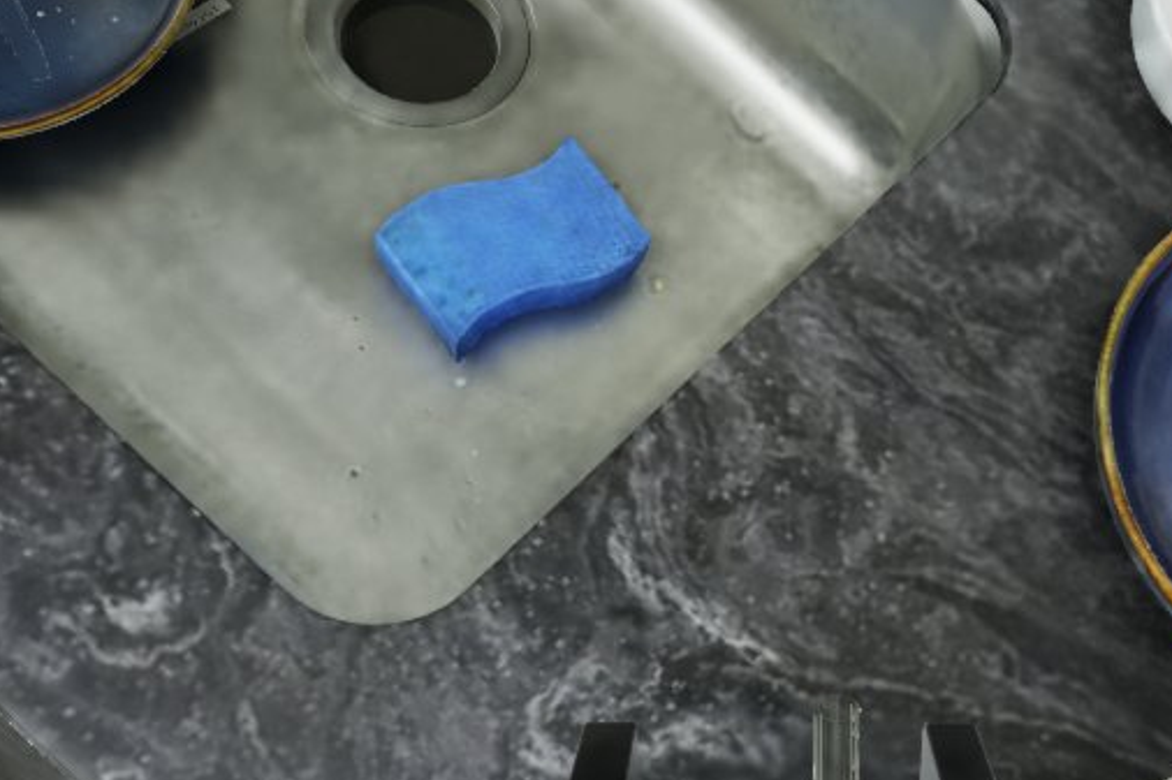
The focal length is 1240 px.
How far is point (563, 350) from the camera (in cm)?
61.8
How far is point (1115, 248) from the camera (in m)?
0.53
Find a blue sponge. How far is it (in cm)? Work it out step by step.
Pixel: (473, 258)
Edges: (405, 296), (618, 195)
Span in the image = √((618 - 405)² + (296 - 195)²) = 236 px
True span ≈ 11.7 cm
Distance = focal length × true span / span in the image = 1240 × 11.7 / 236 = 61.5 cm
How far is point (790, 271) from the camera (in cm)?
65.2
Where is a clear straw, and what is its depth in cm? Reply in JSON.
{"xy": [830, 727], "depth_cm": 26.8}
